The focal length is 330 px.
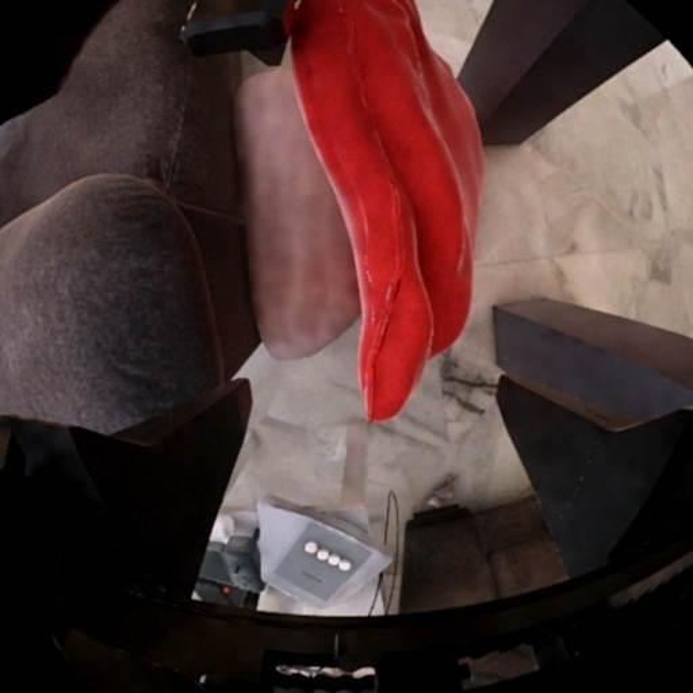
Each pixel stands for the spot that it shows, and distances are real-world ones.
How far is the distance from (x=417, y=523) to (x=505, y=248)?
67.1 centimetres

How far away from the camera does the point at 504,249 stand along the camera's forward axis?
2.150ft

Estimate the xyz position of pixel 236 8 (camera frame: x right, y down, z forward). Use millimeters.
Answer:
(-58, -176, 102)

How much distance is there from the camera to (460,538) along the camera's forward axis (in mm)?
629

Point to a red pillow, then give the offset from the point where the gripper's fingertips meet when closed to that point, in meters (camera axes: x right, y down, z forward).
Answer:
(372, 108), offset (0.004, -0.150, 0.043)

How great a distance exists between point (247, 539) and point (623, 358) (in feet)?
1.792

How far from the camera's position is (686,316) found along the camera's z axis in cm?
63.4

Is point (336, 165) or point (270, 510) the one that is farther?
point (270, 510)

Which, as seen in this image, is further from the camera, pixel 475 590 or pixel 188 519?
pixel 475 590

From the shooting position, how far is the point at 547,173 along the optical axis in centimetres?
60.1

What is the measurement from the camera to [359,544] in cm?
40.5

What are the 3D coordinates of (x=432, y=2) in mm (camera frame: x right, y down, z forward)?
(219, -880, 501)

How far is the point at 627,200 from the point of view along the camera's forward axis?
587 mm

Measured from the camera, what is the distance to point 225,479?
8.7 centimetres

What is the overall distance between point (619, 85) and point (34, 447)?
1205 millimetres

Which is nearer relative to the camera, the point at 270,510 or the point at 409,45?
the point at 409,45

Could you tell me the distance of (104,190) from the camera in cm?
16.7

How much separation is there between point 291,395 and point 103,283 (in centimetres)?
62.8
